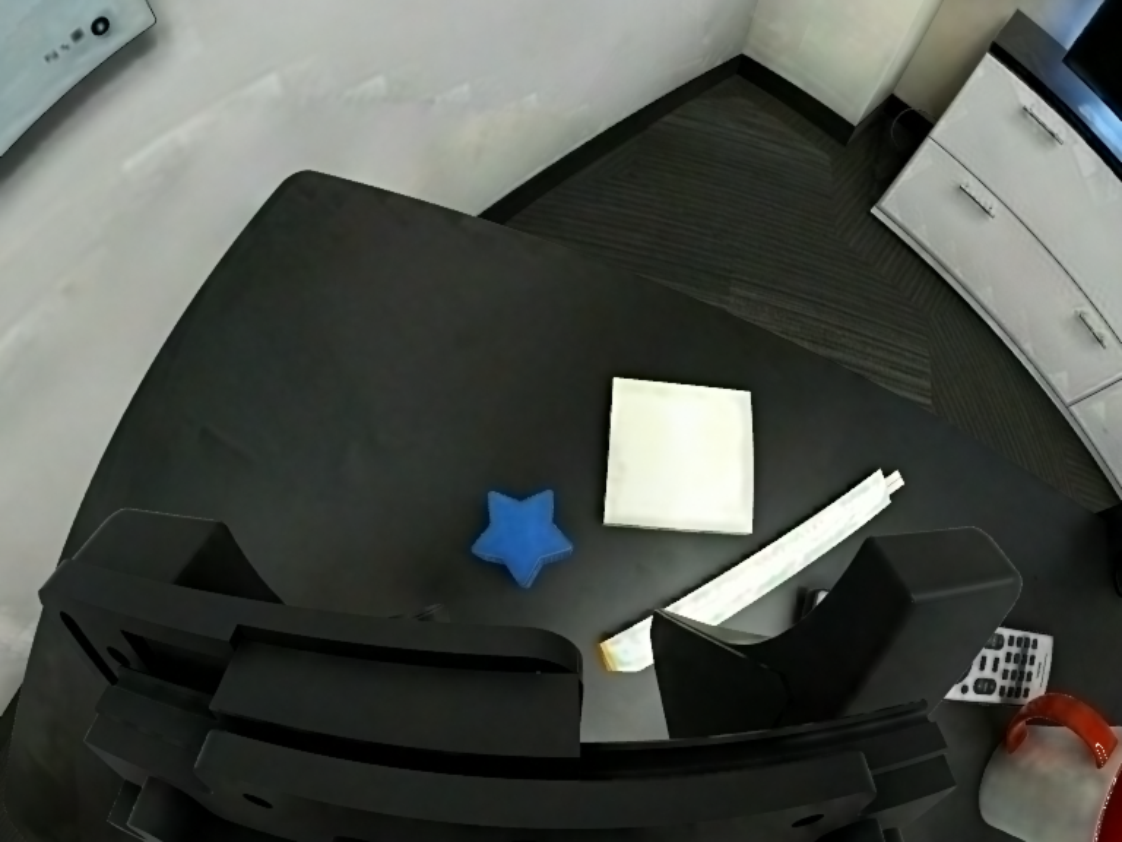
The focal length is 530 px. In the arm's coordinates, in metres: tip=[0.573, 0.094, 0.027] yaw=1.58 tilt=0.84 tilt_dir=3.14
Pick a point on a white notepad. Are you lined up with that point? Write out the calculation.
White notepad: pixel (659, 443)
Going straight down, the gripper lands at: (550, 612)
Gap right in the picture ≈ 0.055 m
Gap up in the picture ≈ 0.084 m
Picture right, in the arm's axes = (cos(yaw), sin(yaw)) = (cos(1.58), sin(1.58)) = (-0.009, 1.000)
Picture up, in the arm's axes = (-sin(yaw), cos(yaw)) = (-1.000, -0.009)
Move = gap right · picture right + gap up · picture up = 0.055 · (-0.009, 1.000) + 0.084 · (-1.000, -0.009) = (-0.084, 0.054) m
Goal = tip + move = (0.573, 0.094) + (-0.084, 0.054) = (0.489, 0.148) m
Distance to move = √((-0.084)² + 0.054²) = 0.100 m
Lined up (within 0.02 m)? 0.100 ≥ 0.02, so no
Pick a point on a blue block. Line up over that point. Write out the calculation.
Blue block: pixel (512, 519)
Going straight down, the gripper lands at: (550, 612)
Gap right in the picture ≈ -0.018 m
Gap up in the picture ≈ 0.040 m
Picture right, in the arm's axes = (cos(yaw), sin(yaw)) = (cos(1.58), sin(1.58)) = (-0.009, 1.000)
Picture up, in the arm's axes = (-sin(yaw), cos(yaw)) = (-1.000, -0.009)
Move = gap right · picture right + gap up · picture up = -0.018 · (-0.009, 1.000) + 0.040 · (-1.000, -0.009) = (-0.040, -0.018) m
Goal = tip + move = (0.573, 0.094) + (-0.040, -0.018) = (0.533, 0.076) m
Distance to move = √((-0.040)² + (-0.018)²) = 0.044 m
Lined up to begin with (within 0.02 m)? 0.044 ≥ 0.02, so no
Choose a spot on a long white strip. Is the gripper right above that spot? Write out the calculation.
Long white strip: pixel (764, 563)
Going straight down, the gripper lands at: (550, 612)
Gap right in the picture ≈ 0.109 m
Gap up in the picture ≈ 0.021 m
Picture right, in the arm's axes = (cos(yaw), sin(yaw)) = (cos(1.58), sin(1.58)) = (-0.009, 1.000)
Picture up, in the arm's axes = (-sin(yaw), cos(yaw)) = (-1.000, -0.009)
Move = gap right · picture right + gap up · picture up = 0.109 · (-0.009, 1.000) + 0.021 · (-1.000, -0.009) = (-0.022, 0.109) m
Goal = tip + move = (0.573, 0.094) + (-0.022, 0.109) = (0.551, 0.203) m
Distance to move = √((-0.022)² + 0.109²) = 0.111 m
Lined up (within 0.02 m)? 0.111 ≥ 0.02, so no
